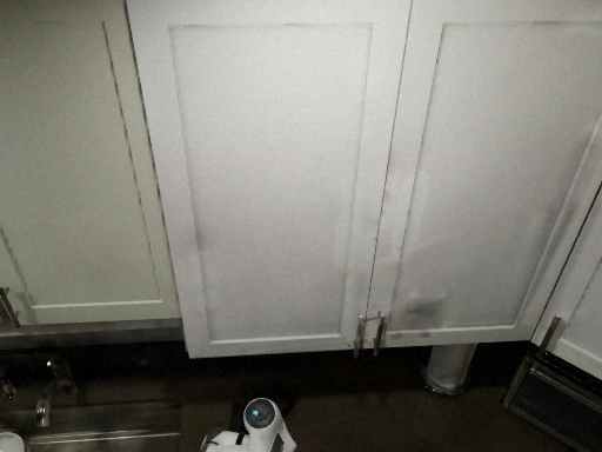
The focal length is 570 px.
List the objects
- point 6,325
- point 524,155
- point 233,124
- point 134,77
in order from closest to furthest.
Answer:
point 134,77, point 233,124, point 524,155, point 6,325

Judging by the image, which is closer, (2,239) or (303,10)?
(303,10)

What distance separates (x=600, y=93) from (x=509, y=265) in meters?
0.448

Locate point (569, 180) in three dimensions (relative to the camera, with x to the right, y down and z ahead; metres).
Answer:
(0.560, -0.094, 1.187)

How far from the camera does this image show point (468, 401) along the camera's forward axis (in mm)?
1883

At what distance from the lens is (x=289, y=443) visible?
139.7cm

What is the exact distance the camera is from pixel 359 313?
1.396 m

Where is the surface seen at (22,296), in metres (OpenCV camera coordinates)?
(-0.624, 0.157, 1.278)

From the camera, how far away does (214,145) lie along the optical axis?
106.2 centimetres

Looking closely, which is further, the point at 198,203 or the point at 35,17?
the point at 198,203

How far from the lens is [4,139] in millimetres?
1027

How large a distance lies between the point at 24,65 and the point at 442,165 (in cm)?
77.9

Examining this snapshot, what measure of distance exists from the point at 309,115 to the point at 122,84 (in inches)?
12.97

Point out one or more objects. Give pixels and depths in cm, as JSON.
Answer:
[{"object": "cabinet door", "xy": [298, 276], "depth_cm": 131.0}, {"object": "paper towel holder", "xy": [422, 381], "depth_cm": 192.0}]

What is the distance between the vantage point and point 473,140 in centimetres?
110.2

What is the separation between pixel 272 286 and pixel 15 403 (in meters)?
1.091

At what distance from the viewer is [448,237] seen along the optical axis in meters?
1.266

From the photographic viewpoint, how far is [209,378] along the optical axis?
76.00 inches
